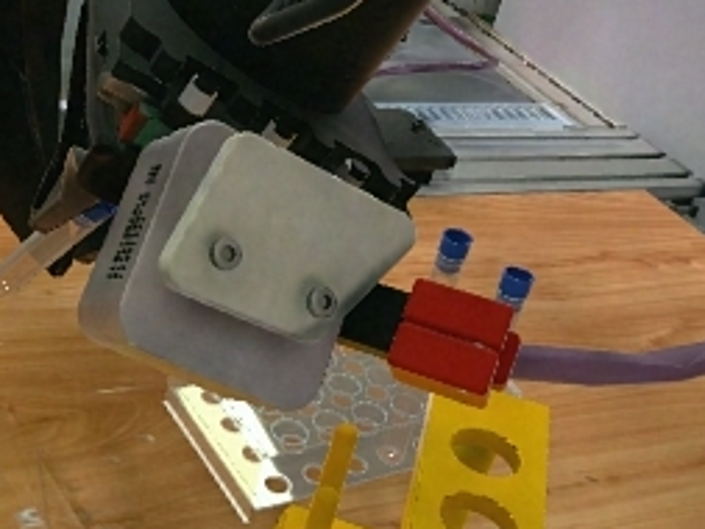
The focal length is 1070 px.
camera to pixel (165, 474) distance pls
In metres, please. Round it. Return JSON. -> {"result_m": 0.42}
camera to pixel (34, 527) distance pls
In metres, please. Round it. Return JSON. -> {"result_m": 0.38}
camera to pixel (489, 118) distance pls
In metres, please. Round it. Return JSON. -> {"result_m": 0.83}
